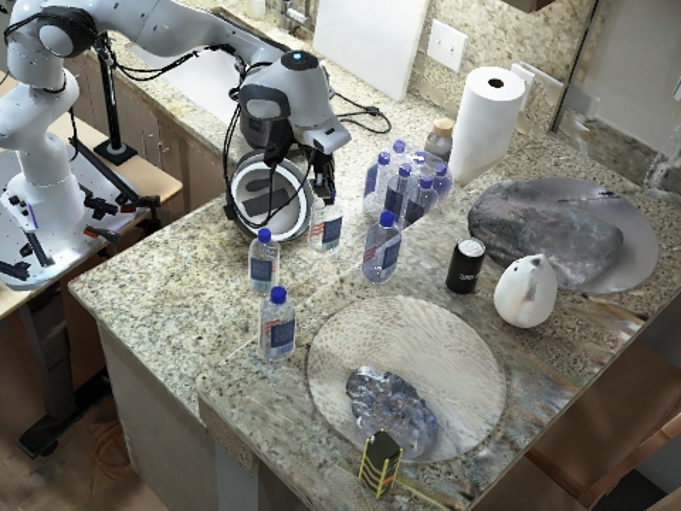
The 3D distance between the blue capped water bottle at <373, 263> and the surface at <454, 386> comes to 0.30 m.
The blue capped water bottle at <373, 263> appears at a camera distance of 1.67 m.
From where the picture was taken, the round woven placemat at <383, 330> is about 1.63 m away.
Looking through the camera, the surface at <454, 386> is about 1.55 m away.
Of the surface at <200, 239> and the surface at <63, 34>, the more distant from the viewpoint is the surface at <200, 239>.
